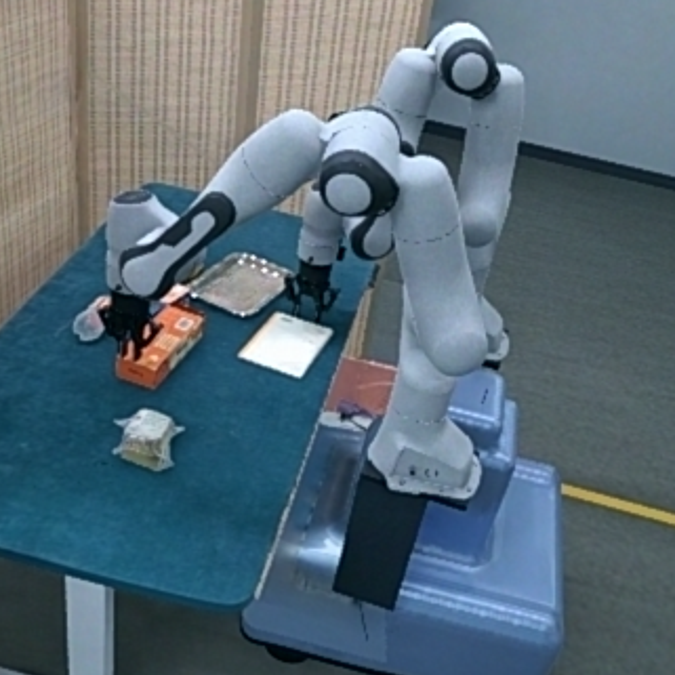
Relative to the camera, the white book seen at x=272, y=350 sits at a depth of 1.96 m.
Comparing the tray seen at x=234, y=287 with point x=251, y=551, the nearer to the camera is point x=251, y=551.
Of the snack bag seen at x=139, y=436 and point x=341, y=301, nearest the camera position is the snack bag seen at x=139, y=436.
The straight-line distance between the snack bag seen at x=139, y=436 and the white book seen at x=272, y=350 is 0.46 m.
The distance from the camera to point x=53, y=417 is 1.66 m.
In this photo, of point x=394, y=549 and point x=198, y=242, the one closer to the camera is point x=198, y=242.
The distance from the camera to point x=337, y=358 is 1.98 m.
Point x=446, y=257 lies at roughly 1.40 m from the camera.
